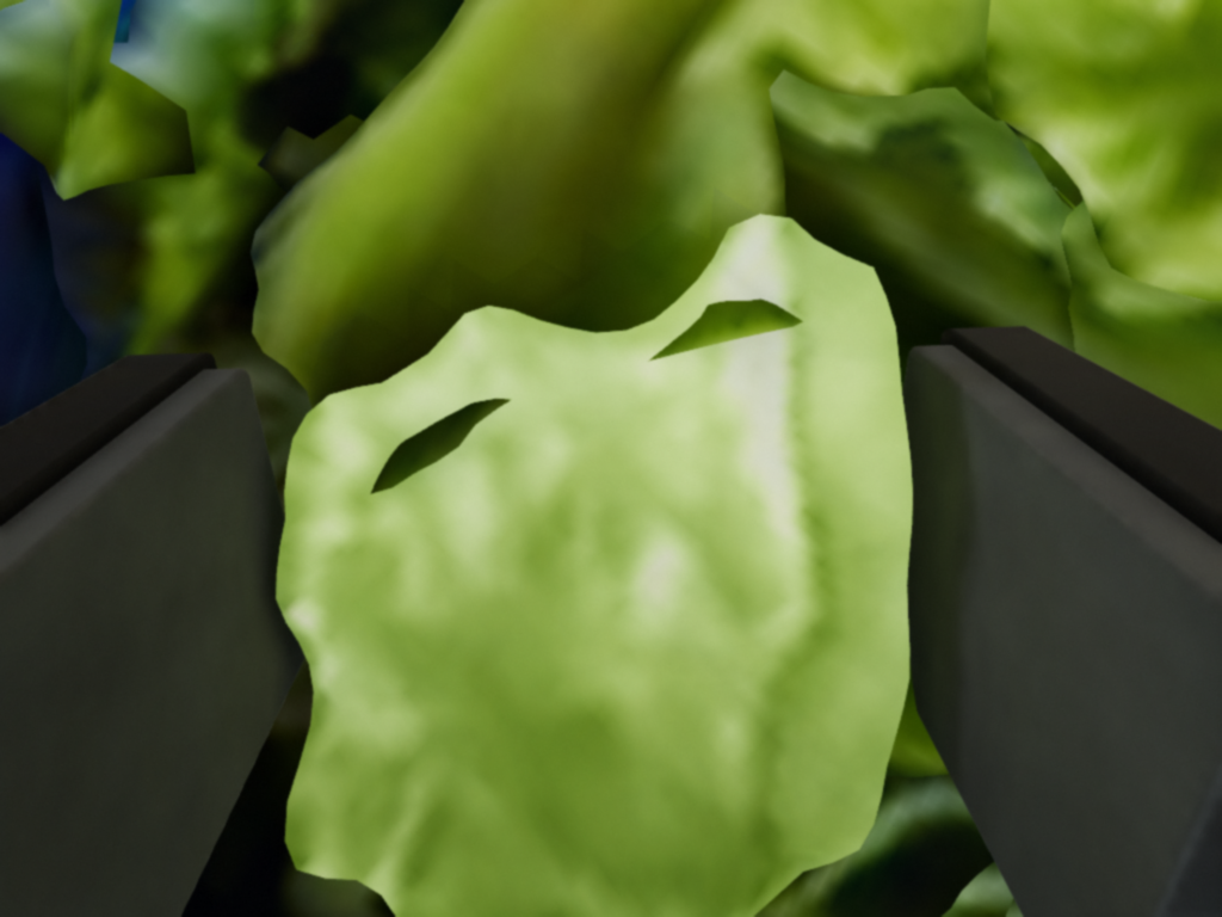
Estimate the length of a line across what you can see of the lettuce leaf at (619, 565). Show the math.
Physical size ≈ 4.7 cm
Endpoints: (278, 565), (908, 565)
Size in the image = 908 - 278 = 630 px
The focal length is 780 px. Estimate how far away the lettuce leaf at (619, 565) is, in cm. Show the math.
Depth = focal length * physical size / size in the image = 780 * 4.7 / 630 = 5.8 cm
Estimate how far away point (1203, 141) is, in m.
0.060
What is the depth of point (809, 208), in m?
0.071
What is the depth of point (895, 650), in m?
0.053
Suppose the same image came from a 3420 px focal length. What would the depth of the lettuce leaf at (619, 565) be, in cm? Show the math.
Depth = focal length * physical size / size in the image = 3420 * 4.7 / 630 = 25.5 cm
